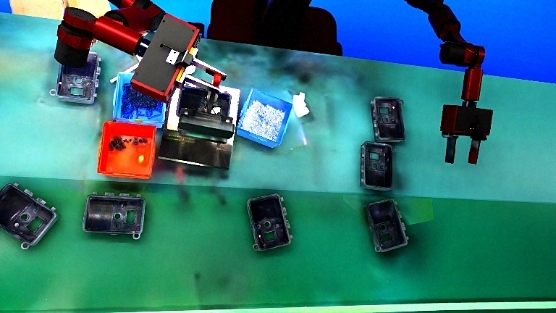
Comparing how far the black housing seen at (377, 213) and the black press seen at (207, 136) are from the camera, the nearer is the black press.
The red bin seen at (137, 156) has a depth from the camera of 115 centimeters.
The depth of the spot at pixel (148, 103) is 118 centimeters.
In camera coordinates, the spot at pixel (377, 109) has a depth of 137 centimeters.
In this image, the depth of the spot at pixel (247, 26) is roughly 179 centimeters.
